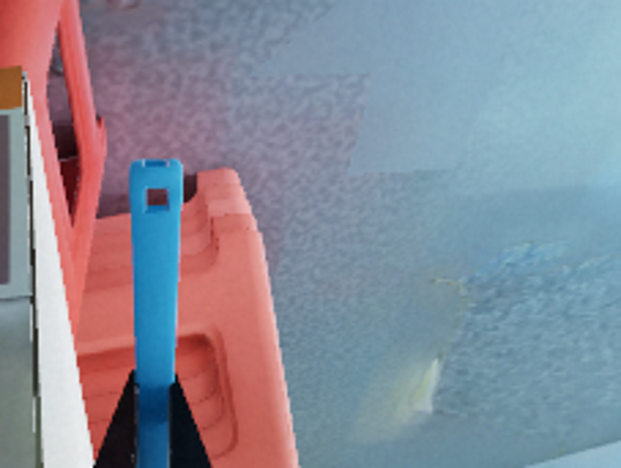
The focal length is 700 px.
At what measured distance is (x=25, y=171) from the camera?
0.789ft

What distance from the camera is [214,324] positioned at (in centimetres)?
68.2

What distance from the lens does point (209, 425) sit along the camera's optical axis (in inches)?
24.77

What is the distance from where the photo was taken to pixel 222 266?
0.723 meters

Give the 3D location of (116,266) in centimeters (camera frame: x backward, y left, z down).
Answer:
(-71.8, 20.5, 3.5)

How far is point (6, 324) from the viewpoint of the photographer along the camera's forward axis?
19.0 cm

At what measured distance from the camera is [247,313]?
69.4cm

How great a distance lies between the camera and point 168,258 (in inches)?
4.45

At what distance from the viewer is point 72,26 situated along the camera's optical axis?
548 mm

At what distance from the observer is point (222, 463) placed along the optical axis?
60.4cm
